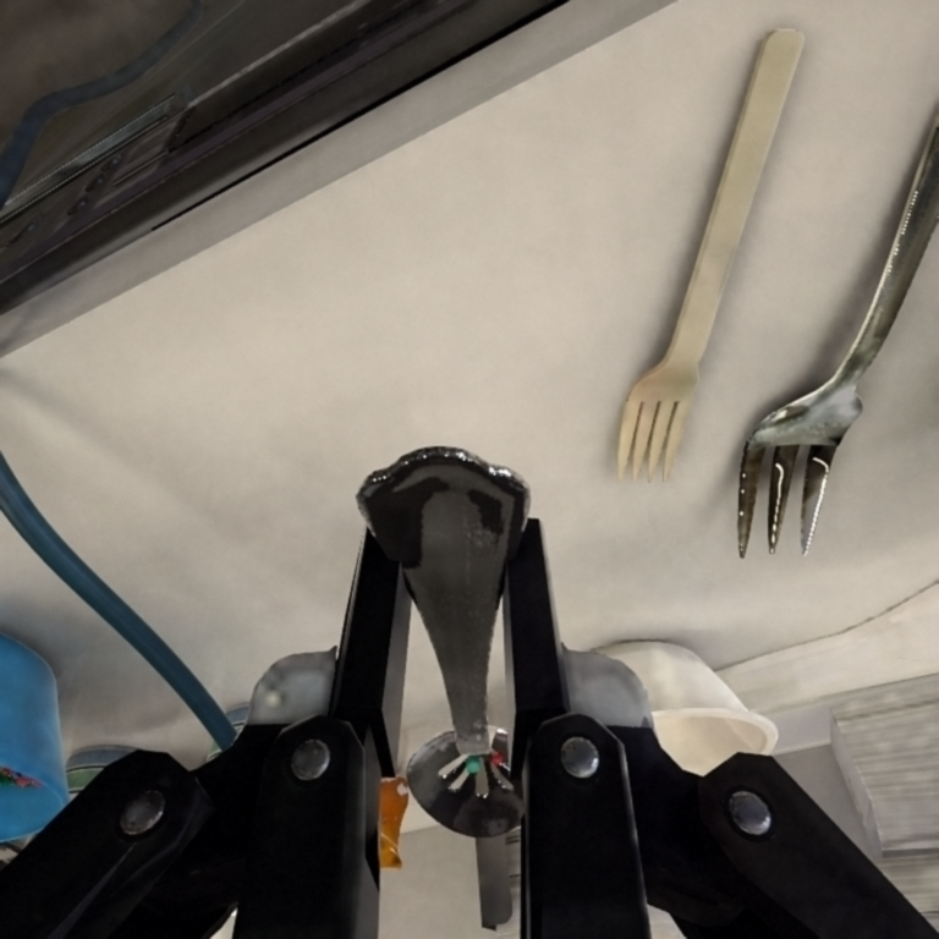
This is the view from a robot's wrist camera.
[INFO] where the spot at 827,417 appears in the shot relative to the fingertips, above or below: above
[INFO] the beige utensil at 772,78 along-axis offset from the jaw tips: 10 cm
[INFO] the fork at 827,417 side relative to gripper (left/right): right
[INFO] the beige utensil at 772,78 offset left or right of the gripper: 8 cm right
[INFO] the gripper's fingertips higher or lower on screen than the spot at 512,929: higher
